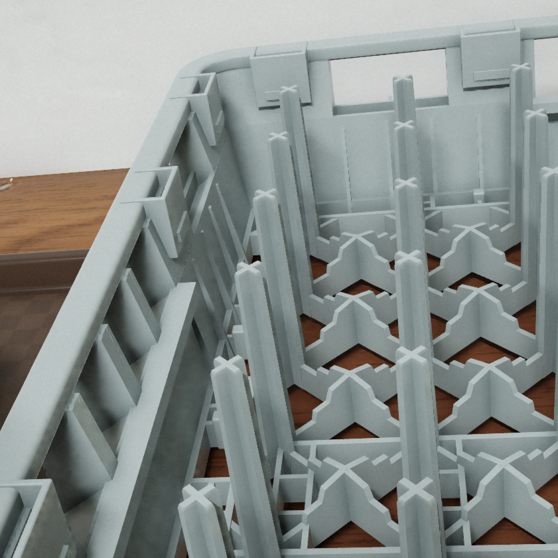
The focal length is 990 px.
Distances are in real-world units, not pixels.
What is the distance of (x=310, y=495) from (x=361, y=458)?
0.074 ft

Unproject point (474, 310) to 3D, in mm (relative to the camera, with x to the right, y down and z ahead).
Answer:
(84, 14, 429)

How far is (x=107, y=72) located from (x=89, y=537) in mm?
397

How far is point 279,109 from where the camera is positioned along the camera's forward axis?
52.2 cm

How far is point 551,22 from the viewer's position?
0.49 meters

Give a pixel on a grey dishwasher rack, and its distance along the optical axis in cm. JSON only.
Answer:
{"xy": [162, 265], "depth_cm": 39.0}

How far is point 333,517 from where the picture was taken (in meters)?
0.35

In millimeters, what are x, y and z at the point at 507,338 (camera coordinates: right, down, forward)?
(97, 25, 425)

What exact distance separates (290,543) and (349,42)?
10.72 inches

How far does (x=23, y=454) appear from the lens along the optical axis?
264 millimetres

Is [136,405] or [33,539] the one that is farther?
[136,405]

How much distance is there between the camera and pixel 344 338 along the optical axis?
1.440ft

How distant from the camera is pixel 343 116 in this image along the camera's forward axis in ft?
1.70

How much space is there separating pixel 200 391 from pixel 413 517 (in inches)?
6.97

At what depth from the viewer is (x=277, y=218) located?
383 millimetres

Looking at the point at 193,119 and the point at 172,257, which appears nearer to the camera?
the point at 172,257

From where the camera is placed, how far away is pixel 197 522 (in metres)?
0.25

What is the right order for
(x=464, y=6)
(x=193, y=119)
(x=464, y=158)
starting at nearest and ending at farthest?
(x=193, y=119) → (x=464, y=158) → (x=464, y=6)
